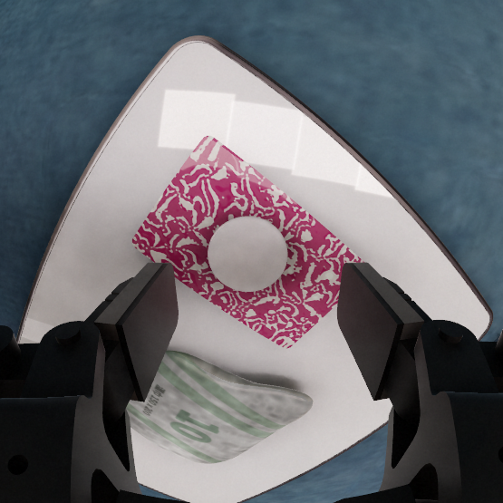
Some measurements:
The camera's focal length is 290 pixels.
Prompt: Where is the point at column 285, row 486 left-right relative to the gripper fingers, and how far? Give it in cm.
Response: Just about 2.6 centimetres to the right.

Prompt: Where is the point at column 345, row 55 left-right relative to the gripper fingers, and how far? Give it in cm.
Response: Just about 3.6 centimetres to the right.

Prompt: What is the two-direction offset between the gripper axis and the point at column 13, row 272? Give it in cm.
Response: Shift 14.0 centimetres to the left and 1.3 centimetres down.

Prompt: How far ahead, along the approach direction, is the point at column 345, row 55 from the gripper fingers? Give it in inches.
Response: About 1.5 inches.

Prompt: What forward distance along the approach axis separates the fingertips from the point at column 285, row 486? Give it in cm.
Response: Close to 3.9 centimetres.

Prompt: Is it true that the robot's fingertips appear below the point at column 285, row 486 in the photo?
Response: No.

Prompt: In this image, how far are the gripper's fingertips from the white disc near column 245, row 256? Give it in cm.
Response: roughly 2.1 centimetres

